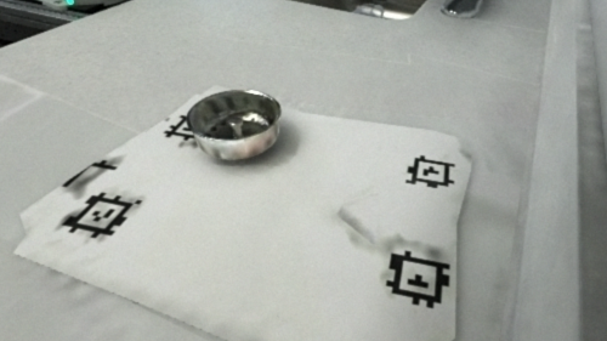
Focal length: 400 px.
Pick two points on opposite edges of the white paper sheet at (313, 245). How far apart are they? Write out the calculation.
Physical span ~ 30.4 cm
Edge pixels: (52, 191), (456, 275)
Span in pixels = sqrt((456 - 52)**2 + (275 - 191)**2) = 413 px
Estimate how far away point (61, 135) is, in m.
0.362
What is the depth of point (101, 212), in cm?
29.1
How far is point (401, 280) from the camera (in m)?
0.258
